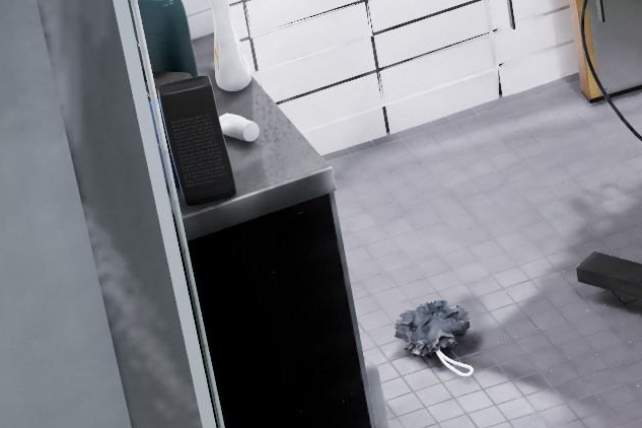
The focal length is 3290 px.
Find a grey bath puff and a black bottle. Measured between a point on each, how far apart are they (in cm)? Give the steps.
Grey bath puff: at (427, 323), depth ≈ 543.4 cm
Black bottle: at (194, 128), depth ≈ 417.3 cm
Gap across the image ≈ 53.6 cm
Depth gap = 543.4 - 417.3 = 126.1 cm
Total distance = √(gap across the image² + depth gap²) = √(53.6² + 126.1²) = 137.0 cm
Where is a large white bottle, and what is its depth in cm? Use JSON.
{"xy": [232, 56], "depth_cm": 442.7}
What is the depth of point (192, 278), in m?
4.243
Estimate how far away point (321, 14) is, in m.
5.977
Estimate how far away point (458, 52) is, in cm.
610.8
